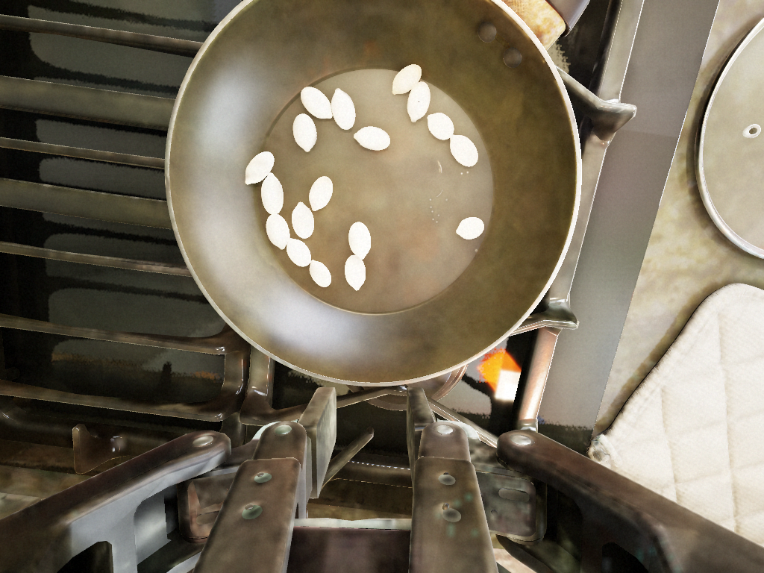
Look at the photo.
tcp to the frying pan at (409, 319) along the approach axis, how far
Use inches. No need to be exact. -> 3 in ahead.
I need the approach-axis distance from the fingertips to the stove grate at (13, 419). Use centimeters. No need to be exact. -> Estimated 14 cm.
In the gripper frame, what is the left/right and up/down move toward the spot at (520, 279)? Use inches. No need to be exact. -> Move the gripper 3 in right and 2 in up.
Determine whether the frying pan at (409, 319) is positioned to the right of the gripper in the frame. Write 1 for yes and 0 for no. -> 1
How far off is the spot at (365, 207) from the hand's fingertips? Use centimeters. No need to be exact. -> Approximately 12 cm.
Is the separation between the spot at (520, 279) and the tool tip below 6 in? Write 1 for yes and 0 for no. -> 1
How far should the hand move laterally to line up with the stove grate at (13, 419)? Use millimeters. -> Something like 286 mm left.
